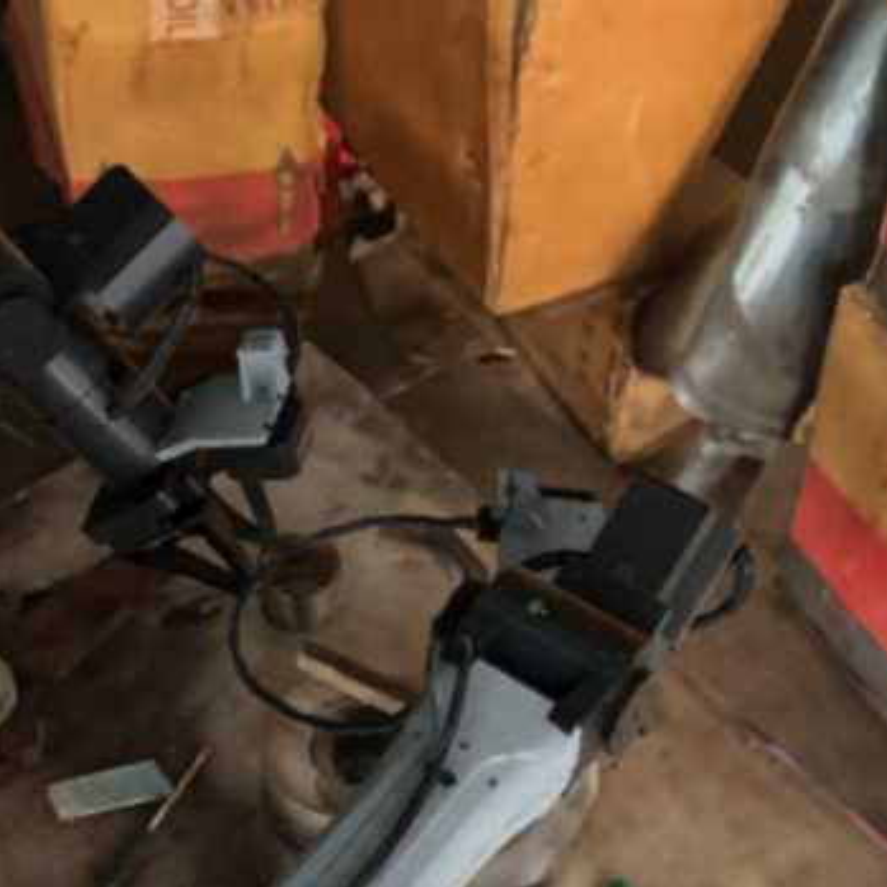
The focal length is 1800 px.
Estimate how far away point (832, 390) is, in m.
1.67
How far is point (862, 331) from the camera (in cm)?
159.1
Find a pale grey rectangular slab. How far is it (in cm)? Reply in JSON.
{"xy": [120, 794], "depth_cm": 118.9}
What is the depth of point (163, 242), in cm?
92.5
